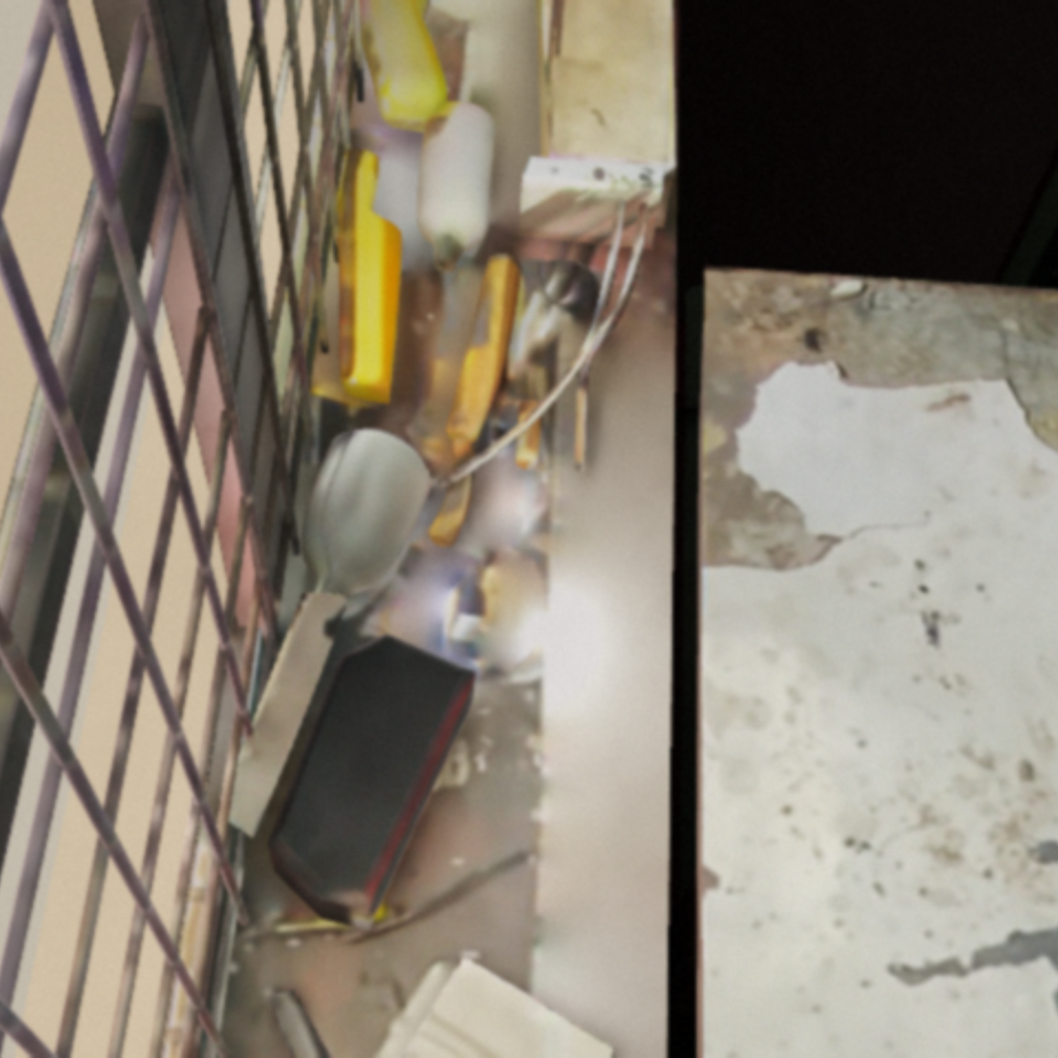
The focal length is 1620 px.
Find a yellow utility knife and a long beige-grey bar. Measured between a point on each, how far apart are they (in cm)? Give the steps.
Yellow utility knife: at (366, 261), depth ≈ 71.3 cm
Long beige-grey bar: at (314, 624), depth ≈ 59.8 cm
Difference in the image plane ≈ 15.4 cm
Depth difference = 71.3 − 59.8 = 11.5 cm
Total distance = √(difference in the image plane² + depth difference²) = √(15.4² + 11.5²) = 19.2 cm
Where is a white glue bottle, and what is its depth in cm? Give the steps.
Pixel: (459, 139)
Opposite edges: (419, 184), (489, 190)
Size in the image = √((489 − 419)² + (190 − 184)²) = 70 px
Physical size ≈ 3.2 cm
Distance = focal length × physical size / size in the image = 1620 × 3.2 / 70 = 74.1 cm
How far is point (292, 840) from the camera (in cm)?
56.7
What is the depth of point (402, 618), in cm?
65.3
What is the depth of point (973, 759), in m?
0.559
